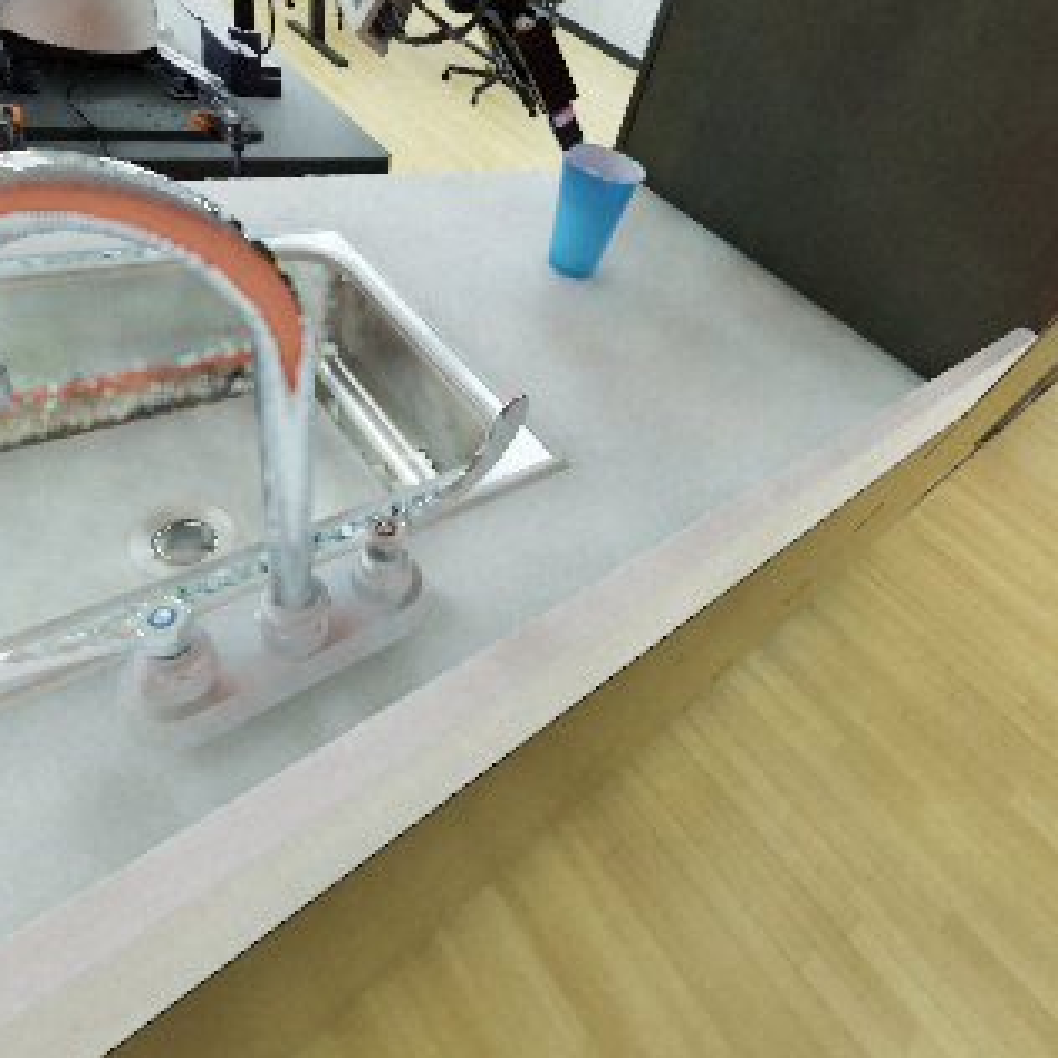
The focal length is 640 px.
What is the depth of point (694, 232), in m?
0.895
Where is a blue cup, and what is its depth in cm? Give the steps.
Location: (587, 232)
Opposite edges: (550, 267), (613, 150)
Size in the image = √((613 − 550)² + (267 − 150)²) = 133 px
Physical size ≈ 13.5 cm
Depth = focal length × physical size ÷ size in the image = 640 × 13.5 ÷ 133 = 65.0 cm
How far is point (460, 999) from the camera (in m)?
0.927
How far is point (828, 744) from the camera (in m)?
1.389
